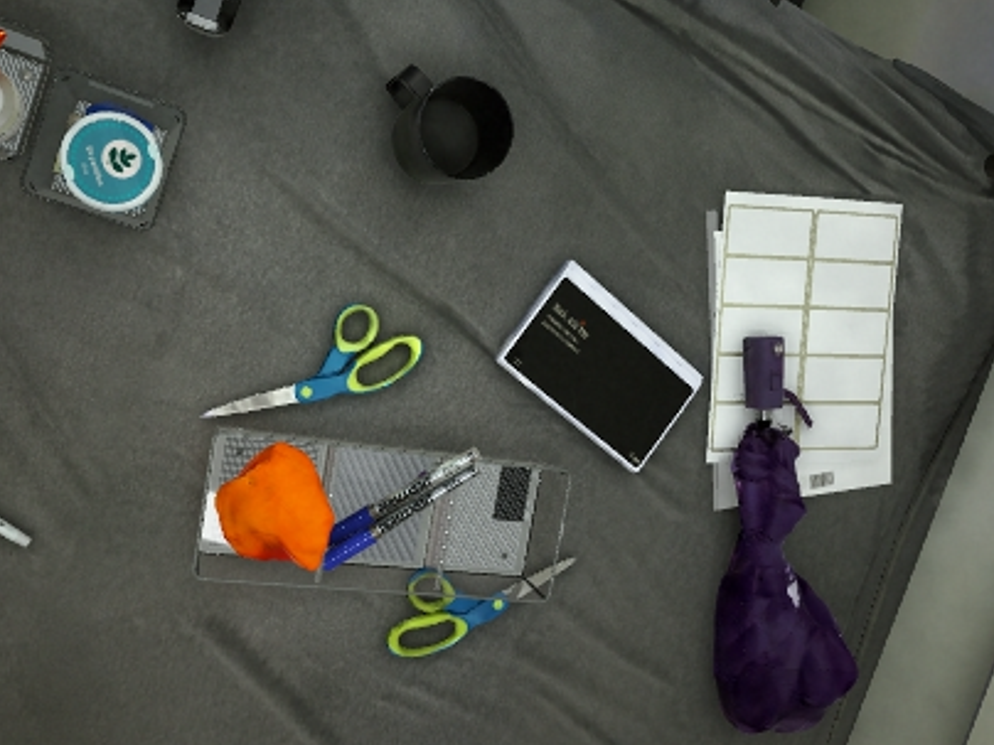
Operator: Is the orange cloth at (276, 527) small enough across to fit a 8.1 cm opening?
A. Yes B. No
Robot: B
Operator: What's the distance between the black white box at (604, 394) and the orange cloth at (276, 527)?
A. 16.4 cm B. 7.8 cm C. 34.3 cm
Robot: C
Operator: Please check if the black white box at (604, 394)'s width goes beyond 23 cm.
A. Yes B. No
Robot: B
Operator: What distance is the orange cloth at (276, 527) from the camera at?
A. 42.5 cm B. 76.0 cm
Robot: B
